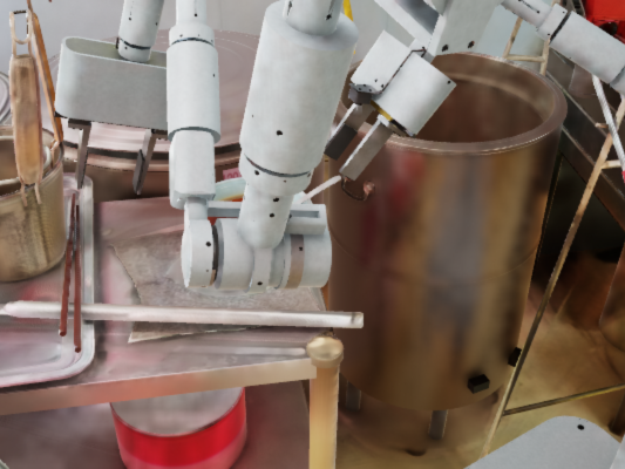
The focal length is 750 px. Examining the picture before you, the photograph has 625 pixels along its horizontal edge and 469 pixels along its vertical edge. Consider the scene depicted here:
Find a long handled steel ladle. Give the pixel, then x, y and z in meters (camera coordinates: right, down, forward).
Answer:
(94,311), at (-0.260, 0.091, 0.896)

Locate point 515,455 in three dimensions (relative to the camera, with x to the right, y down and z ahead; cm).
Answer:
(35.7, 38.9, 131.1)

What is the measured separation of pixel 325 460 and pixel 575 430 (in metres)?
0.586

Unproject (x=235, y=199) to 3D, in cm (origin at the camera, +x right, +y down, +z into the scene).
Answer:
(-11.4, -5.1, 110.1)

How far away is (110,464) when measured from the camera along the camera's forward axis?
3.840 ft

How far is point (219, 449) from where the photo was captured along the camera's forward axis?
112.4 centimetres

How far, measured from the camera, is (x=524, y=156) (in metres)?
1.275

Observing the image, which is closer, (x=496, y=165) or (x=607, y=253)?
(x=496, y=165)

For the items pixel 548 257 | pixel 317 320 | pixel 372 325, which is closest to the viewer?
pixel 317 320

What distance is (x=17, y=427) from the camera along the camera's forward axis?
1.227 metres

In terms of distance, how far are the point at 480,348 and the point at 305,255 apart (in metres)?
0.894

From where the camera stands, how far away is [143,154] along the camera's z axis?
0.963 m

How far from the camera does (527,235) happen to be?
140.8 centimetres

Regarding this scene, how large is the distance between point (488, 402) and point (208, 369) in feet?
3.837

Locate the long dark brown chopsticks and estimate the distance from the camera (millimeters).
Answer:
[70,229], 1049 millimeters

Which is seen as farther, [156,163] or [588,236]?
[588,236]

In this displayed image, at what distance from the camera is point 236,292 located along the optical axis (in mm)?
977

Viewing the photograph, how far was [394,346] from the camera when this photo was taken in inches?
59.76

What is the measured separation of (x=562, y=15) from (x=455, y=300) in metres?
0.610
